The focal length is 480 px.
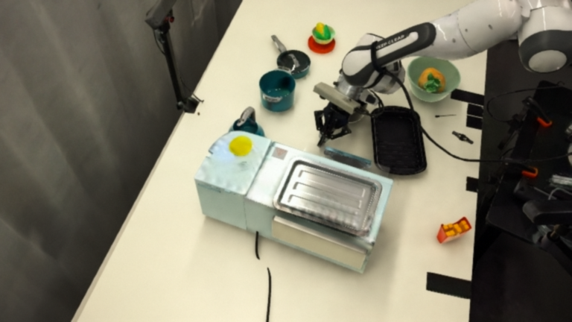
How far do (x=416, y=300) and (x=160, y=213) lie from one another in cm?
71.5

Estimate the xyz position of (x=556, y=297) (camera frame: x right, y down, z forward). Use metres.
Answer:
(1.135, 0.570, 2.029)

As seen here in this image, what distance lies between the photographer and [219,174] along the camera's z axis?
1161 mm

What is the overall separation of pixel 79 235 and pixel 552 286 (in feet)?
6.158

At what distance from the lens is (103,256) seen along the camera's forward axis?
165.1 centimetres

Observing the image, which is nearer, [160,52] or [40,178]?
[40,178]

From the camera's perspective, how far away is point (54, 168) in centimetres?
124.8

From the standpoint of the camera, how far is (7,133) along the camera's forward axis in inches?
41.07

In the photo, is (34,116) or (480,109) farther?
(480,109)

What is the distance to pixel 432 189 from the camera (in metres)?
1.397

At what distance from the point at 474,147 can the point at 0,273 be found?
132.3cm

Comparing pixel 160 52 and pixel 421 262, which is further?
pixel 160 52

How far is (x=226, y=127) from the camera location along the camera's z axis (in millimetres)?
1508

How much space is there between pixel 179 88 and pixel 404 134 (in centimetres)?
71.0

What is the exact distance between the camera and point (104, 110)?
4.645ft

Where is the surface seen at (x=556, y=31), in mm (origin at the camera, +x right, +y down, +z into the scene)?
(536, -256, 959)

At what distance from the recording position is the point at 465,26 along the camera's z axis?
1.044 m

